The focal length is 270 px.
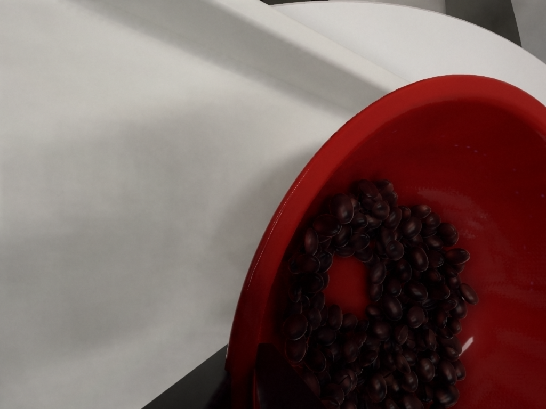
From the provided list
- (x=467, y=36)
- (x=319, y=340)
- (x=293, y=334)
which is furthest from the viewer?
(x=467, y=36)

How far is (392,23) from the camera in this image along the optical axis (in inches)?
7.27

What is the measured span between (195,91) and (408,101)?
0.10 meters

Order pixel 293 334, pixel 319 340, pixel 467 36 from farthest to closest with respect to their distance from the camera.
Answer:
1. pixel 467 36
2. pixel 319 340
3. pixel 293 334

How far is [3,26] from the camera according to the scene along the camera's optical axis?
108 millimetres

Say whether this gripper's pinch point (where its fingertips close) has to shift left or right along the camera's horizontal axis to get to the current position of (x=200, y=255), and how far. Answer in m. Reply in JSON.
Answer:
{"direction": "left", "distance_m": 0.030}

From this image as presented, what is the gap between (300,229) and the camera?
0.11 m

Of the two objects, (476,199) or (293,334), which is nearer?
(293,334)

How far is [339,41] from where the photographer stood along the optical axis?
170 millimetres

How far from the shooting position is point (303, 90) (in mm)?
151

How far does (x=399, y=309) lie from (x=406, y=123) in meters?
0.09

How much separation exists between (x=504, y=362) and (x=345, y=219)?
114 mm

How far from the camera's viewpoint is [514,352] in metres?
0.13

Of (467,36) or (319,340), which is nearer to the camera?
(319,340)

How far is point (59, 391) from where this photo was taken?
11.6 cm

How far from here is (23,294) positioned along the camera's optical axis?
4.39 inches

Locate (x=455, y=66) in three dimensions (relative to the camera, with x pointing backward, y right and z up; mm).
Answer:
(-207, 141, 107)

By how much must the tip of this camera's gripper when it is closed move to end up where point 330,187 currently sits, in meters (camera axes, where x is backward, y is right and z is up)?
(-0.037, 0.031, 0.051)

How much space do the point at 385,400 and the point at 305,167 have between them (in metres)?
0.12

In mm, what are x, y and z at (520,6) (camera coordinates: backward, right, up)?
(-629, 583, 469)

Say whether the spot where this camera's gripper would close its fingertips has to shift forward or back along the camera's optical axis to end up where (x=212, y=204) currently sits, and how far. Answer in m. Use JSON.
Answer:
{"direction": "forward", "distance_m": 0.064}

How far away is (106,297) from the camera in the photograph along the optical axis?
122mm

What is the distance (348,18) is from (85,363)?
9.41 inches

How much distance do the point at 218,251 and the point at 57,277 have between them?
0.07m

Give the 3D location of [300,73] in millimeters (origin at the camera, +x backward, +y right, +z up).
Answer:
(-141, 15, 69)

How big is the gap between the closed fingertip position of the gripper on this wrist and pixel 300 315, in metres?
0.03
